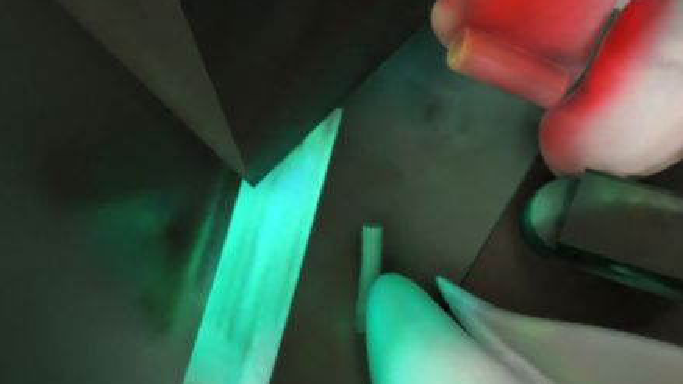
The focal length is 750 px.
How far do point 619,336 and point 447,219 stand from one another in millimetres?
62

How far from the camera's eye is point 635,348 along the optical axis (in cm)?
18.8

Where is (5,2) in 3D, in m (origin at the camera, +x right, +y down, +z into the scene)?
(-0.108, -0.061, 0.244)

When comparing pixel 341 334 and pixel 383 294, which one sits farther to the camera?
pixel 341 334

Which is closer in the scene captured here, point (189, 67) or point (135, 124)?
point (189, 67)

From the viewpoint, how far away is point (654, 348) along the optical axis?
0.187 metres

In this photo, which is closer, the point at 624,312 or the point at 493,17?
the point at 493,17

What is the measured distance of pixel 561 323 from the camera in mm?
197

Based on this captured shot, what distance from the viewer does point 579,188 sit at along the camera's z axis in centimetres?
21.6

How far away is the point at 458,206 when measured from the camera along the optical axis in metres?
0.230

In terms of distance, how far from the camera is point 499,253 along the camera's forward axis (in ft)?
0.795

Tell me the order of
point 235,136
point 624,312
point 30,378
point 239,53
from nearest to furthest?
point 239,53, point 235,136, point 30,378, point 624,312

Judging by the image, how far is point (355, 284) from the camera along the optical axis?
8.79 inches

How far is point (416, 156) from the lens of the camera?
0.233 m

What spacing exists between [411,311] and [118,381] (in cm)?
8.8

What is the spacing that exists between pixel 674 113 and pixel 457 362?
84mm

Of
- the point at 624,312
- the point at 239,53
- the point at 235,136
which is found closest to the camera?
the point at 239,53

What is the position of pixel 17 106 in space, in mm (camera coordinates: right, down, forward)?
(-100, -26, 235)

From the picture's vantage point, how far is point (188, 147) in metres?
0.233

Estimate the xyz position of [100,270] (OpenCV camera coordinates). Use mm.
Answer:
(-71, 23, 223)

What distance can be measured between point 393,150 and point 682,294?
93 millimetres

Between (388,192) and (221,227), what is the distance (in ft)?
0.170

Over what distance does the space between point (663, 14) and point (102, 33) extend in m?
0.150
